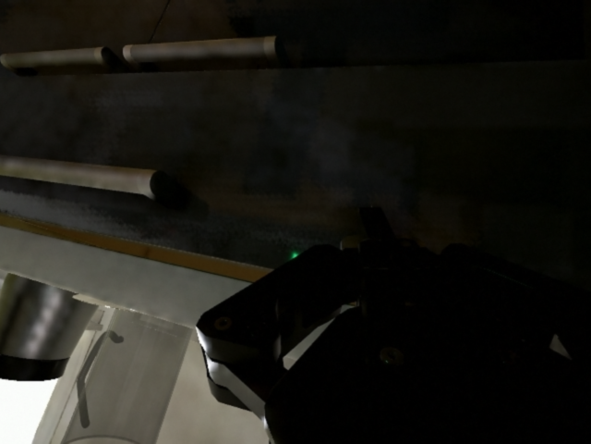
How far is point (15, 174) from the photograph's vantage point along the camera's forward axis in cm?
24.4

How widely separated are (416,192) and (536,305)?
0.088 meters

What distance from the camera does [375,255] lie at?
0.117 m

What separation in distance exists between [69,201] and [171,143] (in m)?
0.095

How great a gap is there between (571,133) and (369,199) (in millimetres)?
105

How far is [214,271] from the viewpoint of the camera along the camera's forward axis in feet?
2.620

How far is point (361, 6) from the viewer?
0.296m

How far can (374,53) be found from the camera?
0.274 metres

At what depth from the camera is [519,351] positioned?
7.2 centimetres

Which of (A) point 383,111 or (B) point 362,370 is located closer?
(B) point 362,370

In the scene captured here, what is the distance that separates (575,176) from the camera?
15.4 cm

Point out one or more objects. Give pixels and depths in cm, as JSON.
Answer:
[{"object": "steel carafe", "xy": [37, 310], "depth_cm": 53.8}]

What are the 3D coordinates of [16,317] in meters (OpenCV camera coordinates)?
(-0.451, 0.154, 0.531)

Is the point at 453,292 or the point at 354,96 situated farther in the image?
the point at 354,96

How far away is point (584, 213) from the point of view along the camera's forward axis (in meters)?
0.148

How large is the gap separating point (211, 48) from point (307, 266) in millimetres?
258

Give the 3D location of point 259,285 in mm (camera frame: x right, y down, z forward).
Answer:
(-11, 20, 103)

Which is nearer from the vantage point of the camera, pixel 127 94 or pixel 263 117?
pixel 263 117
